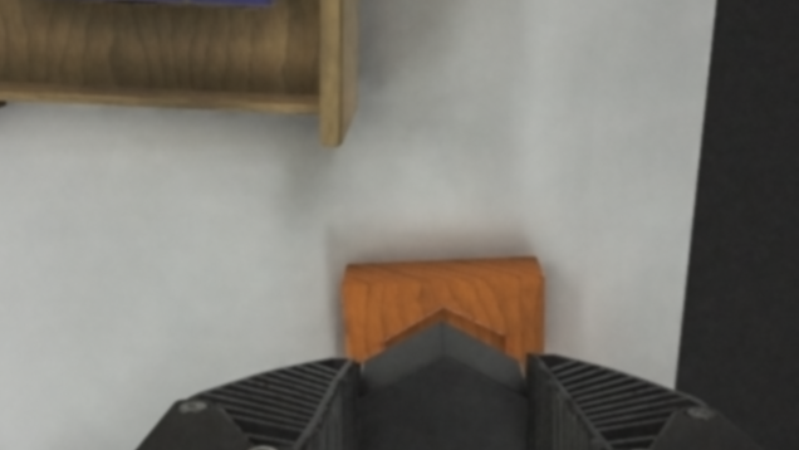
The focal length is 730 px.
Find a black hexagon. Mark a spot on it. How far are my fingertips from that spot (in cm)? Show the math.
Where the fingertips would meet: at (441, 405), depth ≈ 18.1 cm
Black hexagon: at (418, 402), depth ≈ 16.9 cm
Forward = object depth − fingertip depth = 16.9 − 18.1 = -1.2 cm
Right of the fingertips ≈ -0.6 cm
Down from the fingertips ≈ -0.4 cm
Distance = √(forward² + right² + down²) = √((-1.2)² + (-0.6)² + (-0.4)²) = 1.4 cm
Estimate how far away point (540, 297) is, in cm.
23.8
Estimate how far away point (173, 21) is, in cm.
21.5
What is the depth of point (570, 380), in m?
0.158
